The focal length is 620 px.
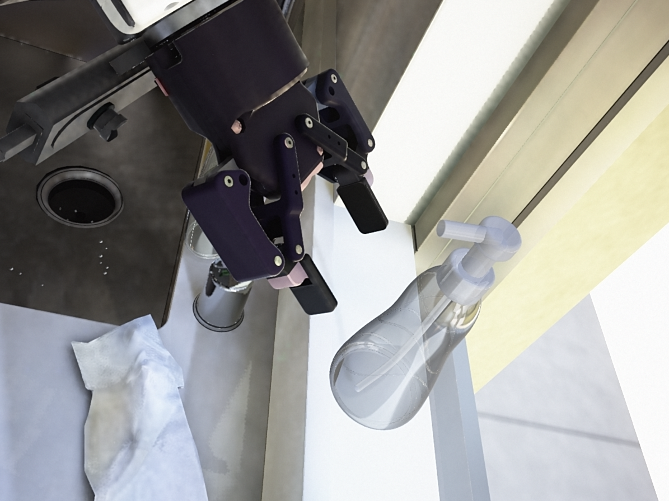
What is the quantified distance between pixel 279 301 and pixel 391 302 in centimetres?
12.9

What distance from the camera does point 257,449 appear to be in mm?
521

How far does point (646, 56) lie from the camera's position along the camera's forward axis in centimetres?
43.5

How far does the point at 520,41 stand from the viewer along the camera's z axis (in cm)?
46.2

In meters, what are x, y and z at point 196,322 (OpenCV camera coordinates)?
(-0.127, 0.067, 0.577)

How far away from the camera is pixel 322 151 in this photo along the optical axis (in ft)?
1.209

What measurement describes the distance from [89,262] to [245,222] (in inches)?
20.96

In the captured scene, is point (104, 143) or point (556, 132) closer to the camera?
point (556, 132)

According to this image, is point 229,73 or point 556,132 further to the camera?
point 556,132

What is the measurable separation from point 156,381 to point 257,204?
199mm

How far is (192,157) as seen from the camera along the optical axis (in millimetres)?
938

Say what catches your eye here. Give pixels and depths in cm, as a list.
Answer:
- clear pump soap dispenser (421, 324): 38.0 cm
- crumpled white paper (153, 440): 45.9 cm

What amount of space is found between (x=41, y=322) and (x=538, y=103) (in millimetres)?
438

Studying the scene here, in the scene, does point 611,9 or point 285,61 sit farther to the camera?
point 611,9

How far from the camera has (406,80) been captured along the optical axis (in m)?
0.489

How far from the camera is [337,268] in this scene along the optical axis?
0.541 metres

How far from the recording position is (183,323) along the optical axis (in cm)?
57.1

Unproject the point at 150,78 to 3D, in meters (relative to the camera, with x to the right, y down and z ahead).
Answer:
(-0.113, -0.105, 0.382)
